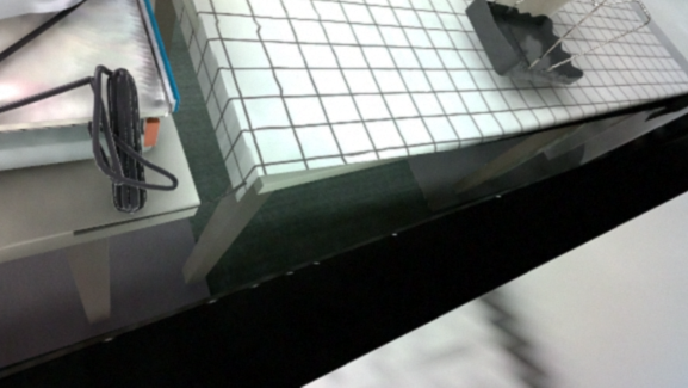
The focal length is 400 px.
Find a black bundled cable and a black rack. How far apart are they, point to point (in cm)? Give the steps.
Black bundled cable: pixel (129, 168), depth ~ 29.3 cm
Black rack: pixel (528, 48), depth ~ 68.4 cm
Offset across the image ~ 54.5 cm
Depth offset = 68.4 - 29.3 = 39.1 cm
Straight-line distance = sqrt(offset across the image**2 + depth offset**2) = sqrt(54.5**2 + 39.1**2) = 67.1 cm
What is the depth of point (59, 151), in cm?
30.8
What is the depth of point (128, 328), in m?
0.909
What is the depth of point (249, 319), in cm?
106.1
